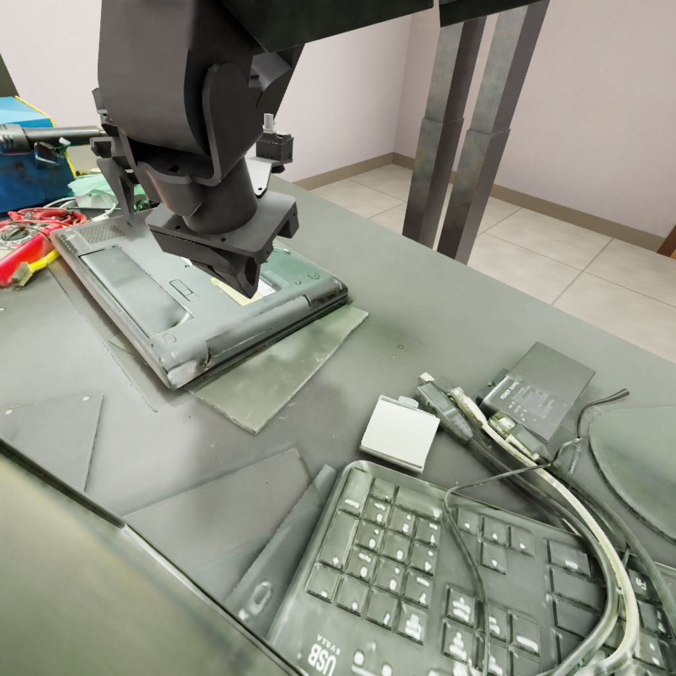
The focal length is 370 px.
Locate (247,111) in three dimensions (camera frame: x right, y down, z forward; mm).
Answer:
(-55, -138, 228)

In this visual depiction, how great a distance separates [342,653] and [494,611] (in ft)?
0.31

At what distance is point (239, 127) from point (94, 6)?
189.6 centimetres

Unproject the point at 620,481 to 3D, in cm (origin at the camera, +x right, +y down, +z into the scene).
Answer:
(24.2, 12.3, 32.0)

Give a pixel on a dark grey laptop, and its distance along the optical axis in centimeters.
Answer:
(188, 356), 35.9 centimeters

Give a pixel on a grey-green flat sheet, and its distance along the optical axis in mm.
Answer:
(267, 369), 397 mm

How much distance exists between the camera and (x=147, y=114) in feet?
0.67

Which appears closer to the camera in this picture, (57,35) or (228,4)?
(228,4)

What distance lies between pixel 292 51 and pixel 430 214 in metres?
0.40

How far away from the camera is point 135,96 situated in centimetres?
20.1

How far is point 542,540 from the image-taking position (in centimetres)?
27.0

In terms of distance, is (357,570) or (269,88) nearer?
(357,570)

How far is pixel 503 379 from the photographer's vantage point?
37.5cm

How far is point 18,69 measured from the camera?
138.4 centimetres

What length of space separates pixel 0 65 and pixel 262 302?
82.3 cm

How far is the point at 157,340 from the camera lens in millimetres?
365

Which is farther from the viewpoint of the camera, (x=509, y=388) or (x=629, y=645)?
(x=509, y=388)

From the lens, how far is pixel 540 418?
0.34 meters

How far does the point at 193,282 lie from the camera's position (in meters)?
0.44
